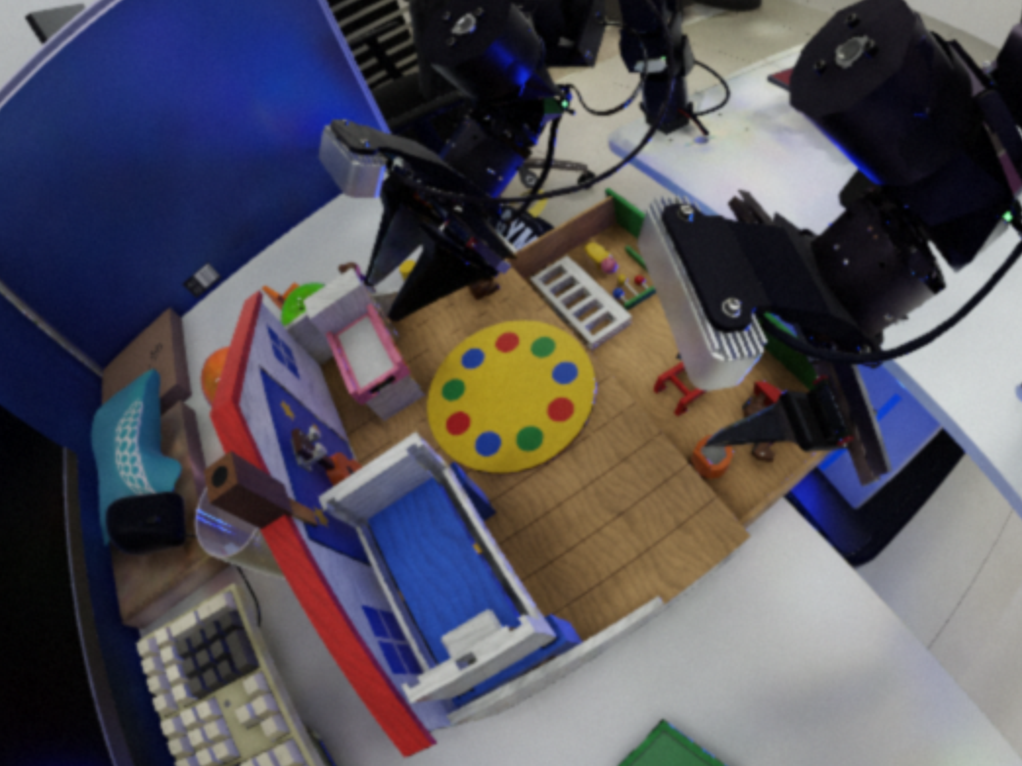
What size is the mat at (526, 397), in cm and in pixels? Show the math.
True size ≈ 13.0 cm
Opposite edges: (428, 397), (595, 397)
Apparent size = 595 - 428 = 167 px
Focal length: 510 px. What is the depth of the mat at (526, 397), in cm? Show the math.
Distance from the camera = focal length · true size / apparent size = 510 · 13.0 / 167 = 39.7 cm
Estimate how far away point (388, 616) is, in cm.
25.0
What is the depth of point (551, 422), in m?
0.362
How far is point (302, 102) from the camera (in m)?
0.596
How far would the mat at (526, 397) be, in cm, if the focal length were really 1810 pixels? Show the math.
Distance from the camera = focal length · true size / apparent size = 1810 · 13.0 / 167 = 140.9 cm
